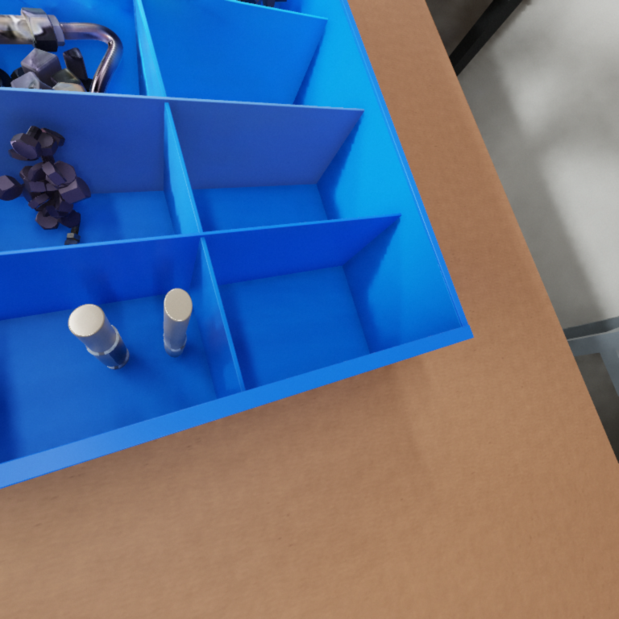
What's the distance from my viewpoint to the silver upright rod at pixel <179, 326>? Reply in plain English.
From the lens, the silver upright rod at pixel <179, 326> is about 20.3 centimeters away.
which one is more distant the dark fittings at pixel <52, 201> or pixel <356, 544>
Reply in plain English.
Between the dark fittings at pixel <52, 201> and pixel <356, 544>, the more distant from the lens is pixel <356, 544>.
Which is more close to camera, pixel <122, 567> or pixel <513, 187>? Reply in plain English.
Of the two, pixel <122, 567> and pixel <513, 187>, the one nearest the camera is pixel <122, 567>.
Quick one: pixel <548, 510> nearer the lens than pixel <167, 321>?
no
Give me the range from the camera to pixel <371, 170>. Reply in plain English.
Measured from the camera, pixel <371, 170> is 32.8 centimeters away.
